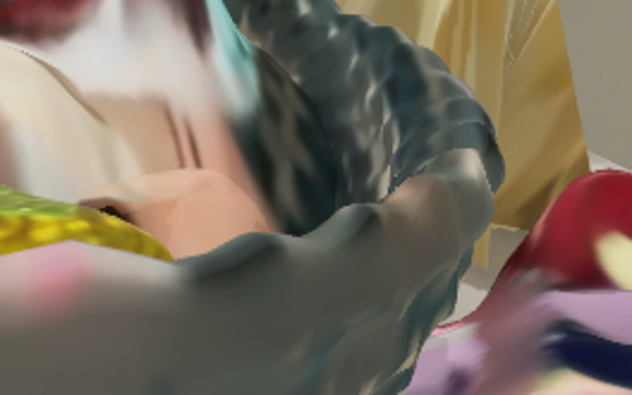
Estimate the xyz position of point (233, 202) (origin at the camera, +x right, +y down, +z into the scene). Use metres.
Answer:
(-0.018, 0.001, 0.127)

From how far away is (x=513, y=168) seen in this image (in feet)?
0.889

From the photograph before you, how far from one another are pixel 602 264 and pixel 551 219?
1.3 centimetres

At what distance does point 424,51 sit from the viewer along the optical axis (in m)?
0.142

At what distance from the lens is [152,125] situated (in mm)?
138

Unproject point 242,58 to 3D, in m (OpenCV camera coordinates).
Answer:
(-0.020, -0.035, 0.164)

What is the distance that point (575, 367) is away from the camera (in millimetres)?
84

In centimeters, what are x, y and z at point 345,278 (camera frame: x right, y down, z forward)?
(0.2, 0.8, 5.8)

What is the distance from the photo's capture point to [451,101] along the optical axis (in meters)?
0.119

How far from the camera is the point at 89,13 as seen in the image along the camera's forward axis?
6.04 inches

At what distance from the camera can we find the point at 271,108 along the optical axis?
0.159 m

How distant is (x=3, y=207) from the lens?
84 mm

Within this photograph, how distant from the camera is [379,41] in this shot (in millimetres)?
155
